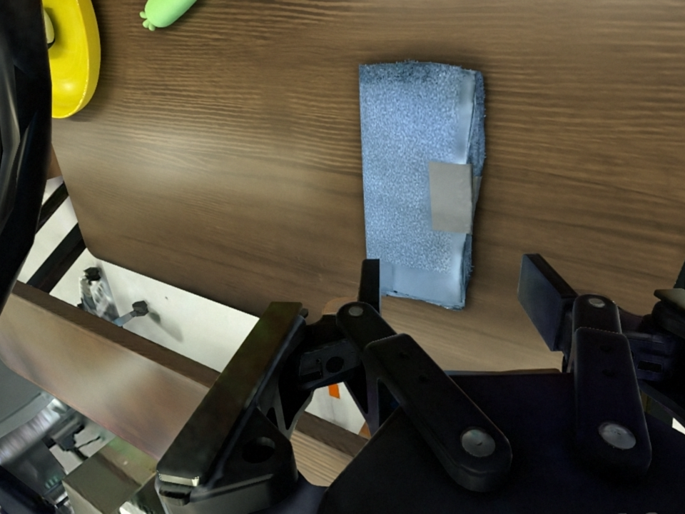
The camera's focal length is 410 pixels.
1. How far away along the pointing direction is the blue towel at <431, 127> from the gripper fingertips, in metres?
0.110 metres
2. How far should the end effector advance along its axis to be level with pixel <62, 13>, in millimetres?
283 millimetres
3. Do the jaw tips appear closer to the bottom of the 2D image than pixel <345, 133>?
yes
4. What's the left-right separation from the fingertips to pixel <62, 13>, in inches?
12.6 inches left
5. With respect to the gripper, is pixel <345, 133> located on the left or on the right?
left
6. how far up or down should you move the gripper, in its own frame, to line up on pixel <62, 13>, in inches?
4.9 inches up
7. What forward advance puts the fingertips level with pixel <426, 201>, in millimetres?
112 millimetres
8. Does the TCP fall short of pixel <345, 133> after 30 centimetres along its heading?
no
